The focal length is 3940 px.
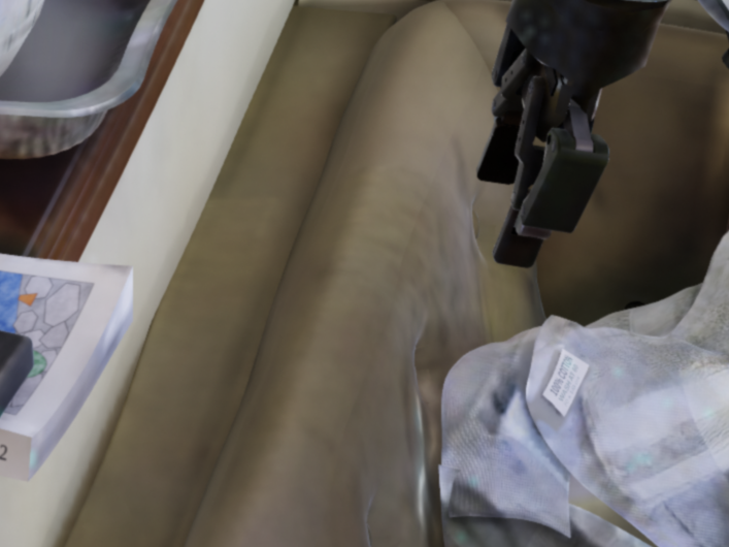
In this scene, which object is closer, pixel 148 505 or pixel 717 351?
pixel 148 505

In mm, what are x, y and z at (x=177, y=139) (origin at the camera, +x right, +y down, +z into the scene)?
(-123, -88, 2595)

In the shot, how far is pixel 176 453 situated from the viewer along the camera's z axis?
2469mm

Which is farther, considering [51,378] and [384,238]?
[384,238]

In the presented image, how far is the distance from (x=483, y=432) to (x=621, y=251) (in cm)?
31.1

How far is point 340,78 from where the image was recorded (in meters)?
2.81

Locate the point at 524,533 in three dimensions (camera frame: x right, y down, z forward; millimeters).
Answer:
(104, 168, 2559)

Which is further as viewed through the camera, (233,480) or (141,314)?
(141,314)

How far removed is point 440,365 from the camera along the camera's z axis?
8.674 feet

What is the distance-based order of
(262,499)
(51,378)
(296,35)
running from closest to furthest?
1. (51,378)
2. (262,499)
3. (296,35)

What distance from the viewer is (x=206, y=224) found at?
2676 millimetres

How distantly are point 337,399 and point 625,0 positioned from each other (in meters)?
0.59

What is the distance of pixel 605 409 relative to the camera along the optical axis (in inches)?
101.10

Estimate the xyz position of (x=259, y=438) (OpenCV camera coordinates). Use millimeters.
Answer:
(-65, 101, 2430)

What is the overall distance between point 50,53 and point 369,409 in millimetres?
435

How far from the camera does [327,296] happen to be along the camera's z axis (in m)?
2.54

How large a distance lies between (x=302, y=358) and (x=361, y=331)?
53mm

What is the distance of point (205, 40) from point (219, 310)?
7.27 inches

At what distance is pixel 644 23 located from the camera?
1.94m

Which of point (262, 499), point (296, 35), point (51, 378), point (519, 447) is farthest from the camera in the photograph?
point (296, 35)

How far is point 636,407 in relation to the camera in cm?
257.9

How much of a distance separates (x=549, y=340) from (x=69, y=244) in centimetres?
58.8

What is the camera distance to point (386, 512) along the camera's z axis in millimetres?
2502
